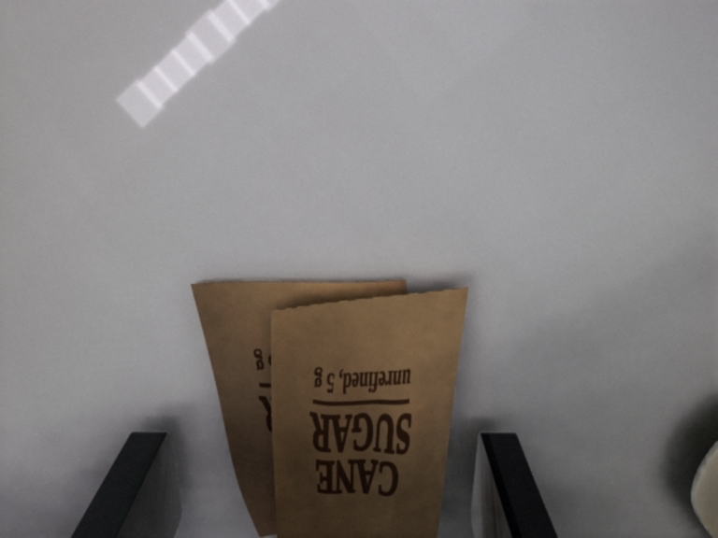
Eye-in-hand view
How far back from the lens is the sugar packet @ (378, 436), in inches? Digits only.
4.2

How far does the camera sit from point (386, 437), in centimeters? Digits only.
10.6

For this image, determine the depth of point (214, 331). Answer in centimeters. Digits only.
10.7

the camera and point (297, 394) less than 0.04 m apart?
Nope.

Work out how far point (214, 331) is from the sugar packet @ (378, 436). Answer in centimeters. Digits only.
3.6

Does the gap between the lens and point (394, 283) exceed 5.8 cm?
Yep.

